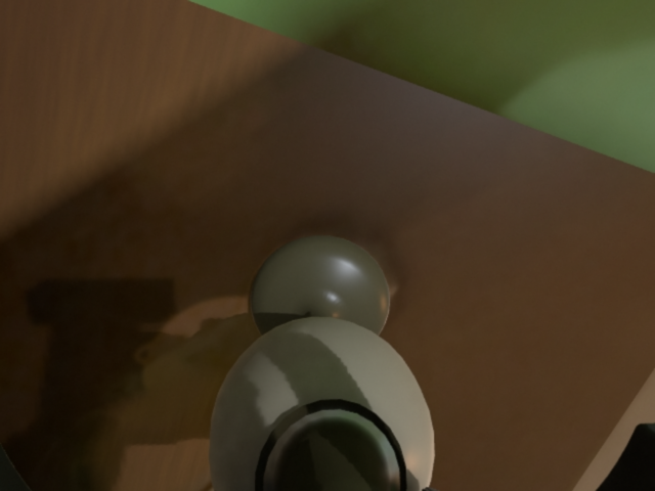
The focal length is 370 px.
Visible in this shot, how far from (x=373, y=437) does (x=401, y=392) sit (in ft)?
0.092

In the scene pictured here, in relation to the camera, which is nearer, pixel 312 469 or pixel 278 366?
pixel 312 469

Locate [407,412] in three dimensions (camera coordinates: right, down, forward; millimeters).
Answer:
(32, 67, 147)

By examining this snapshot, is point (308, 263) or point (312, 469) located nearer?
point (312, 469)

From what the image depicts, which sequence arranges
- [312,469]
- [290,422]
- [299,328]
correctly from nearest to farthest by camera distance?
1. [312,469]
2. [290,422]
3. [299,328]

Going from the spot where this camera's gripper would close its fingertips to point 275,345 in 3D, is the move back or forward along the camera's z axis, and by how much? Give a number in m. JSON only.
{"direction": "forward", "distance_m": 0.030}

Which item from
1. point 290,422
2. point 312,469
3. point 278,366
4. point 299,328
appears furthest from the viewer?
point 299,328

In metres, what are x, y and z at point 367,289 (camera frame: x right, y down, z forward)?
(0.029, 0.032, 0.265)

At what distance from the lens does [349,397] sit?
5.44 inches

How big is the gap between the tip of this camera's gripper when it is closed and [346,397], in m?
0.039

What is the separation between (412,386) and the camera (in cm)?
16.6

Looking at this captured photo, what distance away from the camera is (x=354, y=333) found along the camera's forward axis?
0.173 m

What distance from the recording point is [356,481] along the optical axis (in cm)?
10.1

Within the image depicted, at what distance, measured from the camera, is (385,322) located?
288 millimetres

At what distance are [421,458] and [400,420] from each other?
1.8 centimetres

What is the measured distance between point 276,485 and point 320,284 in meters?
0.147

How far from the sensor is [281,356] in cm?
15.8

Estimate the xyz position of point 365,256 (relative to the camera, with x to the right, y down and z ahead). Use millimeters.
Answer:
(28, 8, 269)

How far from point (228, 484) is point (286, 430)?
3.5 cm

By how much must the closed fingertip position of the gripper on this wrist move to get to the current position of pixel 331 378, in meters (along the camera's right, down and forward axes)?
(0.003, -0.043, 0.006)

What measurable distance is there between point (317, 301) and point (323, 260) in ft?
0.097

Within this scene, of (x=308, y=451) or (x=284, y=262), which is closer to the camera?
(x=308, y=451)

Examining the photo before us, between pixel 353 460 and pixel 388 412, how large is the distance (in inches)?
1.35

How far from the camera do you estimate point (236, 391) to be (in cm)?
15.7

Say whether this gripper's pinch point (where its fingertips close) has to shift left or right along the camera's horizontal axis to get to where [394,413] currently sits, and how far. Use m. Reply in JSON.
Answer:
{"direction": "right", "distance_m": 0.028}

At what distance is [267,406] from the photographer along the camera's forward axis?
14.0 cm

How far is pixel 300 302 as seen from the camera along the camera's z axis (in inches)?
10.30
